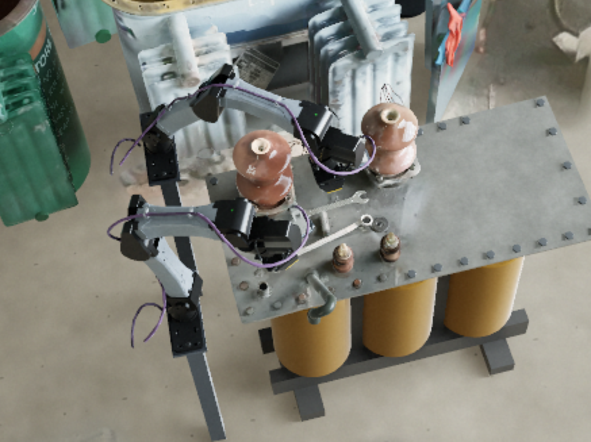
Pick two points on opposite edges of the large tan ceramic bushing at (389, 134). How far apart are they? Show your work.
True size ≈ 17.9 cm
Endpoints: (389, 101), (389, 175)
Size in pixels = 175 - 101 = 74 px
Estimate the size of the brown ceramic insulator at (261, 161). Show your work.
True size ≈ 18.3 cm
Endpoints: (259, 129), (266, 206)
Size in pixels = √((266 - 259)² + (206 - 129)²) = 77 px
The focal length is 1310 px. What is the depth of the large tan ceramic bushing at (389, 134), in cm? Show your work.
Depth = focal length × true size / size in pixels = 1310 × 17.9 / 74 = 316.9 cm
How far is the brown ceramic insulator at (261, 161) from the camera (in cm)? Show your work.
Depth = focal length × true size / size in pixels = 1310 × 18.3 / 77 = 311.3 cm
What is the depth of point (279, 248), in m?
2.591
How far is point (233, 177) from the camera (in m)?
3.218
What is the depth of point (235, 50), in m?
3.598
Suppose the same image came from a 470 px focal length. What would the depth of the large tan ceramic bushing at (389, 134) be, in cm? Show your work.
Depth = focal length × true size / size in pixels = 470 × 17.9 / 74 = 113.7 cm
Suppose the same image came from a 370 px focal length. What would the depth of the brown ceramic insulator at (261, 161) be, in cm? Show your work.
Depth = focal length × true size / size in pixels = 370 × 18.3 / 77 = 87.9 cm
